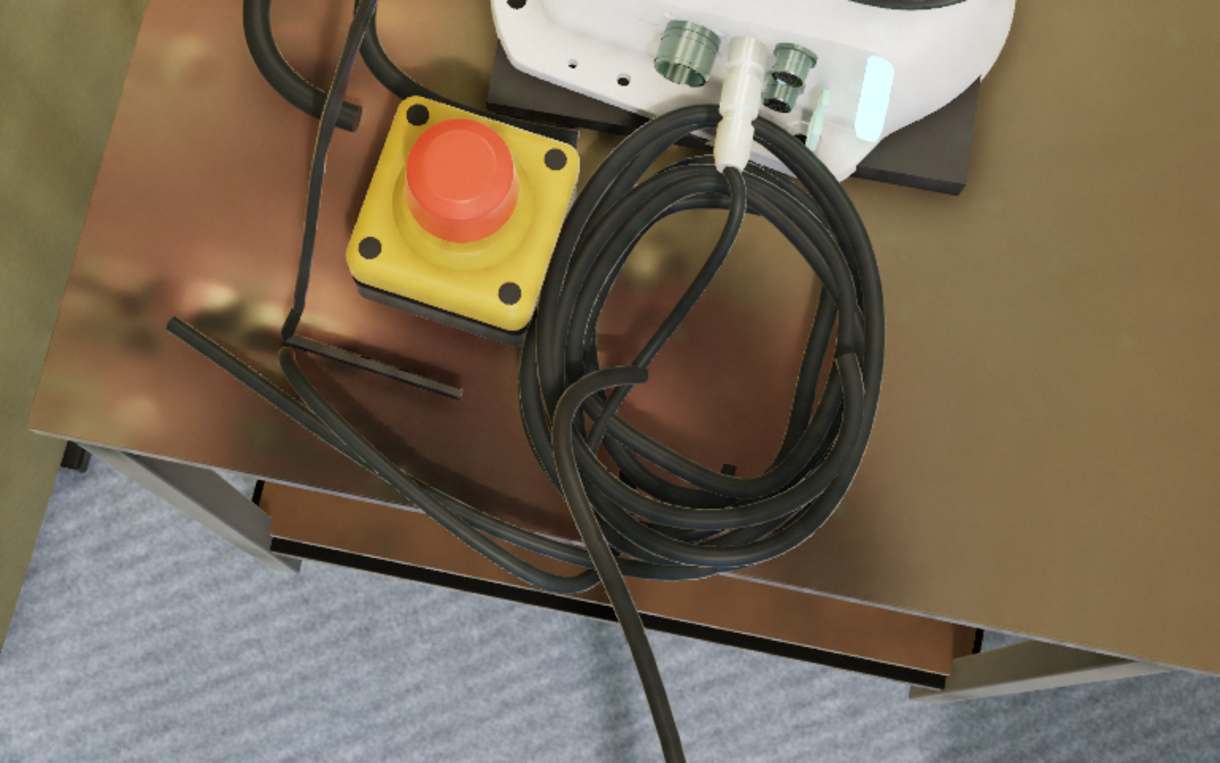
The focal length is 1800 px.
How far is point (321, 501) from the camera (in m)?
1.157
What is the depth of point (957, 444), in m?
0.742
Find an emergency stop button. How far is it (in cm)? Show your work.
Pixel: (429, 248)
Edge pixels: (428, 319), (495, 120)
Apparent size = sqrt((495 - 428)**2 + (319 - 120)**2) = 210 px
Real size ~ 8.5 cm
Distance = focal length * real size / apparent size = 1800 * 8.5 / 210 = 72.9 cm
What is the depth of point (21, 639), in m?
1.284
